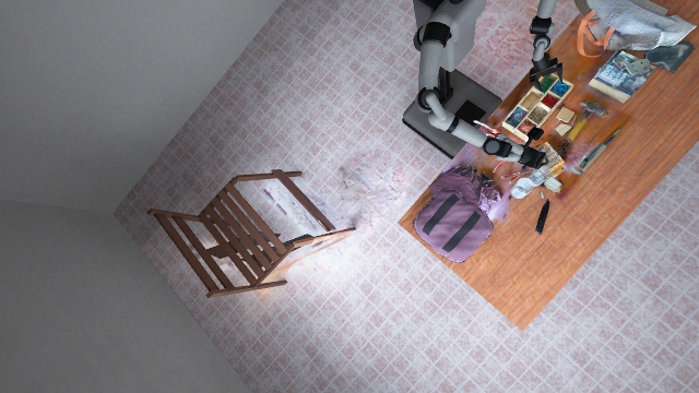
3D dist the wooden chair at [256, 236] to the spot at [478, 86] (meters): 1.7
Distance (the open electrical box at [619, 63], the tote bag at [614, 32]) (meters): 0.2
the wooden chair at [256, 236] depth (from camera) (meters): 2.2
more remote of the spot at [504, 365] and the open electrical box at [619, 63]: spot at [504, 365]
